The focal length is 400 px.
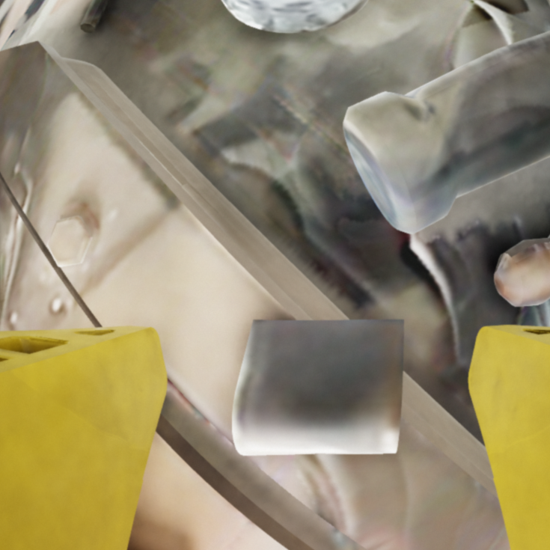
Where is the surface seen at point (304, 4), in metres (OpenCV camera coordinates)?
(0.008, -0.093, 0.114)

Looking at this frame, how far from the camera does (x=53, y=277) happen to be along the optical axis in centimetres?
9.8

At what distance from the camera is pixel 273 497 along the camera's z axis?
0.310 ft

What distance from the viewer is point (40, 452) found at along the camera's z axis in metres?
0.04

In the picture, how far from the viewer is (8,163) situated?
0.345ft

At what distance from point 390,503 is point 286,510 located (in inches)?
1.09

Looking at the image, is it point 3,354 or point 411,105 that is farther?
point 411,105

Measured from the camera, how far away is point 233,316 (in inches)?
3.59

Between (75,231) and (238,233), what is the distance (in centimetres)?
4.6

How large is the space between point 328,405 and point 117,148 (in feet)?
0.28

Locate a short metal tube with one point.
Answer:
(282, 364)

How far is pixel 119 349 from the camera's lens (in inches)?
2.32

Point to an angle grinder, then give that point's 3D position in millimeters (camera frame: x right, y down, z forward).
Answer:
[534,106], at (52, -34, 63)

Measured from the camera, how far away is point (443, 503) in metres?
0.08

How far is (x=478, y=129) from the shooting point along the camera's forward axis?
66 mm

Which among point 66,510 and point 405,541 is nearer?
point 66,510

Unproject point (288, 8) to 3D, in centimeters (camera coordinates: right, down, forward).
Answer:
(0.3, -9.3, 11.7)

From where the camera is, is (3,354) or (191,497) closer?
(3,354)

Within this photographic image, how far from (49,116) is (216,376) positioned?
9.4 cm
